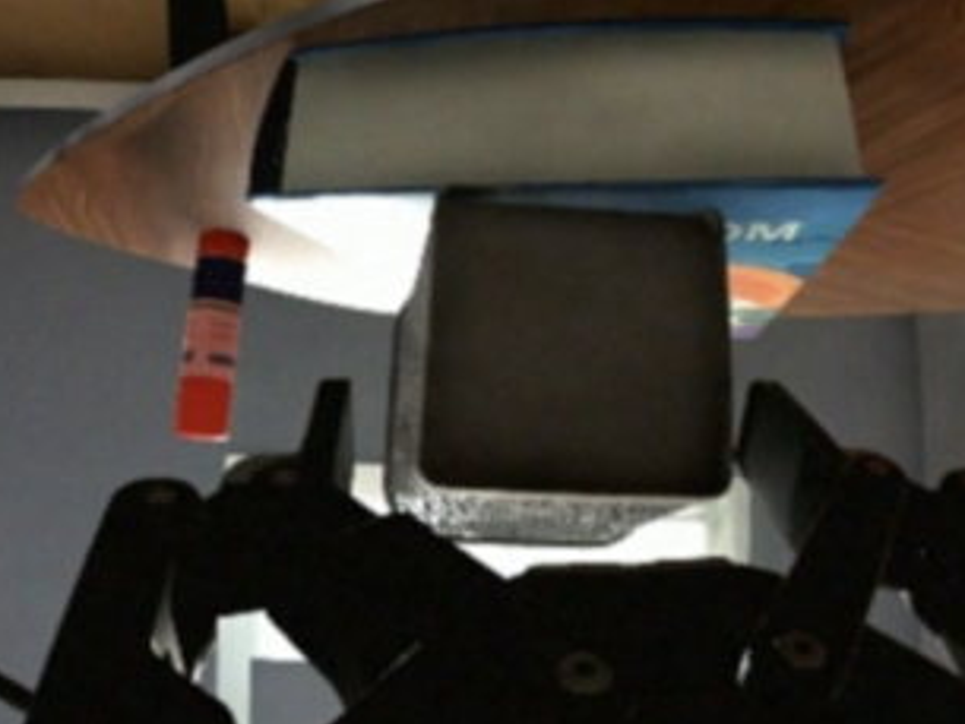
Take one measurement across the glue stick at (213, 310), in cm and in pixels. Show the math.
True size ≈ 8.9 cm
Endpoints: (204, 401), (223, 227)
Size in pixels = √((223 − 204)² + (401 − 227)²) = 175 px
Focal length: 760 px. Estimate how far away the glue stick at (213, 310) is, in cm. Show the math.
Depth = focal length × true size / size in pixels = 760 × 8.9 / 175 = 38.7 cm
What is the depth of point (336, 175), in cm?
20.0
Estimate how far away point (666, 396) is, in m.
0.18
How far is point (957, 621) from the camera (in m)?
0.11
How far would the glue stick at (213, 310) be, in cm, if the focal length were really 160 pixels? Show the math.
Depth = focal length × true size / size in pixels = 160 × 8.9 / 175 = 8.1 cm
